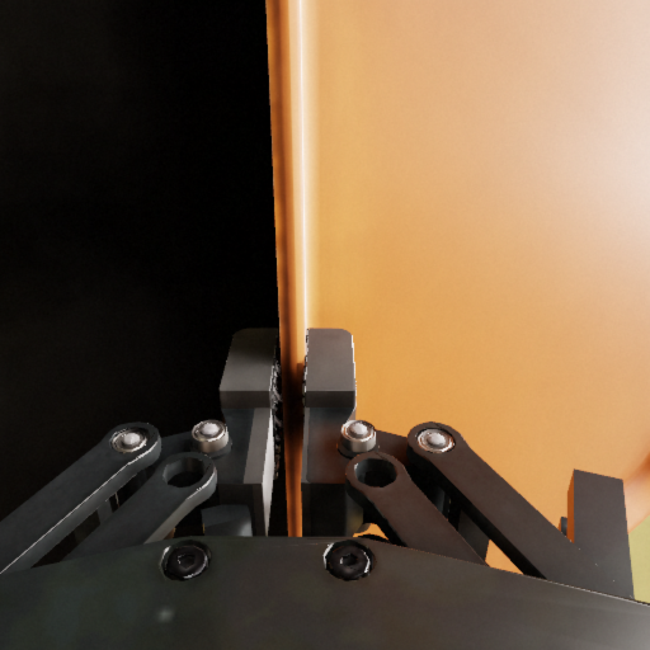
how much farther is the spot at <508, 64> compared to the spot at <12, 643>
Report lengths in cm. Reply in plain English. About 6.4 cm.
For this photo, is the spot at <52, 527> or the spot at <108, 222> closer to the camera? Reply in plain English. The nearer one is the spot at <52, 527>.
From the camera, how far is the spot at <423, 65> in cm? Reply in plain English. Maybe 10.5 cm.
